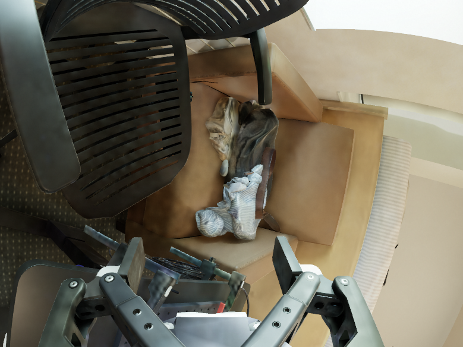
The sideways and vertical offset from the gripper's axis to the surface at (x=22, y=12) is 187 mm left and 206 mm up.
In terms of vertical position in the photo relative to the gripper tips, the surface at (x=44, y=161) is further up.
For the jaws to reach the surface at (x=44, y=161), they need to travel 155 mm left, 45 mm up and 55 mm forward.
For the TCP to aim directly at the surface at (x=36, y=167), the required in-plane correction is 161 mm left and 42 mm up.
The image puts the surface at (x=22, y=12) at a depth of 148 mm.
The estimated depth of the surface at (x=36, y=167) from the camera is 196 mm.
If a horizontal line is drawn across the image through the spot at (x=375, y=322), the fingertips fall above it.
